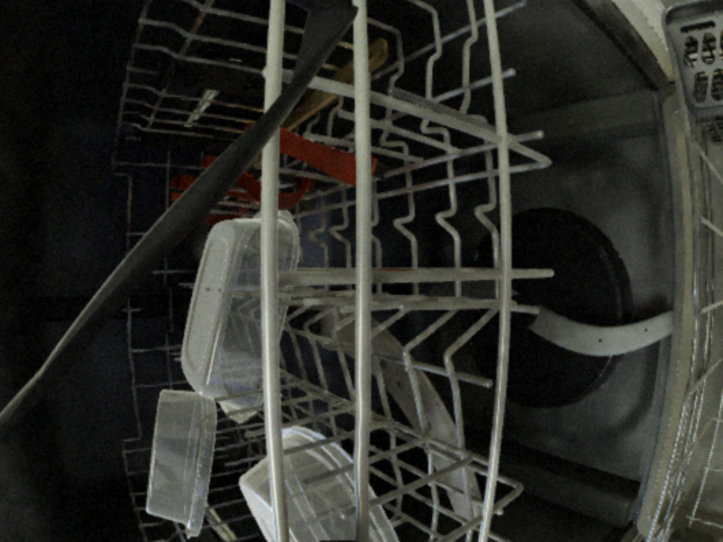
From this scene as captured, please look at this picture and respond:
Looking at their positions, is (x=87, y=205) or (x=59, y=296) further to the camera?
(x=87, y=205)

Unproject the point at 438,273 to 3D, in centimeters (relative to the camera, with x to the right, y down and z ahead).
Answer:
(2.7, 0.1, 14.5)

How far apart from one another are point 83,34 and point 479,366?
713 mm

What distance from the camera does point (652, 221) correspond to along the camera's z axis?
456mm

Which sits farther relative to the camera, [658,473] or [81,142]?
[81,142]

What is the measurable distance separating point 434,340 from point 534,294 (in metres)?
0.264

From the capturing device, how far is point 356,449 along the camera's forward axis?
12.2cm

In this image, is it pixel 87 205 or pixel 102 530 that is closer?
pixel 102 530

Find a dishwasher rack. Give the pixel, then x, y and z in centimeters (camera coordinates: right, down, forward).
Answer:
[401,376], at (3.3, 8.5, 33.1)

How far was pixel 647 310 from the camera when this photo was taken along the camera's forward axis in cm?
46.2

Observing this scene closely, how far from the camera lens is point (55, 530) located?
334mm

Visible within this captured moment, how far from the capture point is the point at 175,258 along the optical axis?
0.611 m

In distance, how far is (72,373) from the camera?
0.512 metres

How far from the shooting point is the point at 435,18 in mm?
256

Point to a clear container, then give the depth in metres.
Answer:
(186, 453), 0.358 metres

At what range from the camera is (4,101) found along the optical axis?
253mm

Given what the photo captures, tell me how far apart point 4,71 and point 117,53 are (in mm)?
148

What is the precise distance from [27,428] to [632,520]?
76.4cm

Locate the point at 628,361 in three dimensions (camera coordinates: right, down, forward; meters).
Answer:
(0.363, 0.117, 0.481)
